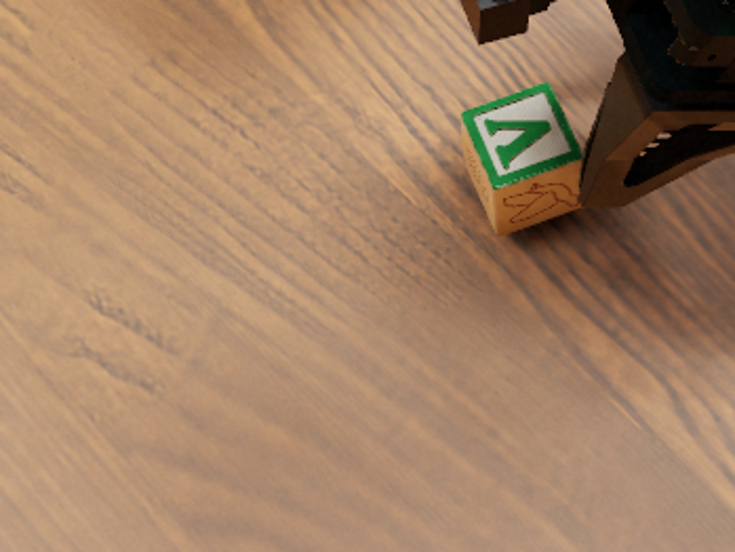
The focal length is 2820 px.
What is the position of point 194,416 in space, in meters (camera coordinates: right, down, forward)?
(-0.051, 0.042, 0.839)

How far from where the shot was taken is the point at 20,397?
2.779ft

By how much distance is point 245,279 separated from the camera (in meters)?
0.86

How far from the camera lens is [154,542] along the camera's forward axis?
82.2cm

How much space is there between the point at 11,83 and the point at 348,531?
0.19 meters

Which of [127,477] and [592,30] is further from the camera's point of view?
[592,30]

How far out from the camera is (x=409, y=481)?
0.82 metres

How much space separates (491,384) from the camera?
83.6cm

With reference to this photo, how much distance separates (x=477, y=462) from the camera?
0.82 meters

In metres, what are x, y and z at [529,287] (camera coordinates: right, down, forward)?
(0.049, 0.004, 0.850)

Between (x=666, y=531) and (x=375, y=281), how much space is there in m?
0.12

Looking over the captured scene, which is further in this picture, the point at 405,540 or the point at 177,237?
the point at 177,237

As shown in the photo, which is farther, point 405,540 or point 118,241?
point 118,241

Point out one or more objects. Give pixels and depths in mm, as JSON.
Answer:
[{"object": "block", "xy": [531, 161], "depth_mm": 836}]

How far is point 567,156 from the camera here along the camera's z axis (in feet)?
2.74

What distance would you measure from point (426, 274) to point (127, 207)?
97 mm

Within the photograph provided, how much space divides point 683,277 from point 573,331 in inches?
1.48

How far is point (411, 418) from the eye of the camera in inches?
32.81
